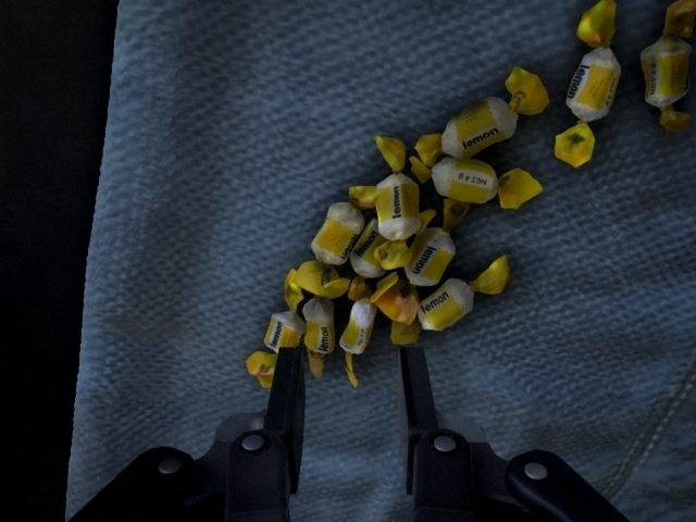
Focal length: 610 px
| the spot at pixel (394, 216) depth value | 9.1 inches. |
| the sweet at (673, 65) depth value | 8.3 inches. |
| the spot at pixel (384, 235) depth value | 9.3 inches. |
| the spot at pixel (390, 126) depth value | 9.3 inches. |
